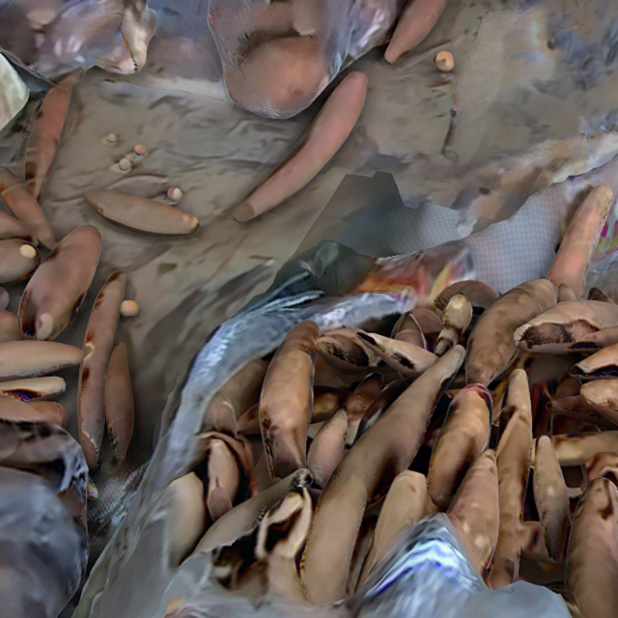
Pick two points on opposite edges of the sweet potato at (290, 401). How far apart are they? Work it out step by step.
Actual size ≈ 2.8 cm
Opposite edges: (259, 399), (312, 404)
Apparent size = √((312 − 259)² + (404 − 399)²) = 53 px
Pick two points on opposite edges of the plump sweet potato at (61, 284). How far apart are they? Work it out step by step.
Actual size ≈ 4.2 cm
Opposite edges: (35, 271), (85, 296)
Apparent size = √((85 − 35)² + (296 − 271)²) = 56 px
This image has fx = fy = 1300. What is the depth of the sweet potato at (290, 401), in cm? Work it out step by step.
Depth = focal length × actual size ÷ apparent size = 1300 × 2.8 ÷ 53 = 68.7 cm
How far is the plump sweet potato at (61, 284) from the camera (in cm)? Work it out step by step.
Depth = focal length × actual size ÷ apparent size = 1300 × 4.2 ÷ 56 = 97.5 cm
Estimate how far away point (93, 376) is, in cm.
93.2
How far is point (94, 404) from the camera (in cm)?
92.0
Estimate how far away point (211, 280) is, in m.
0.975
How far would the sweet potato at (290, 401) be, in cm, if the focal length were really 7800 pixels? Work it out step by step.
Depth = focal length × actual size ÷ apparent size = 7800 × 2.8 ÷ 53 = 412.1 cm
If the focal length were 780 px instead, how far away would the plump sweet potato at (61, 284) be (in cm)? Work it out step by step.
Depth = focal length × actual size ÷ apparent size = 780 × 4.2 ÷ 56 = 58.5 cm
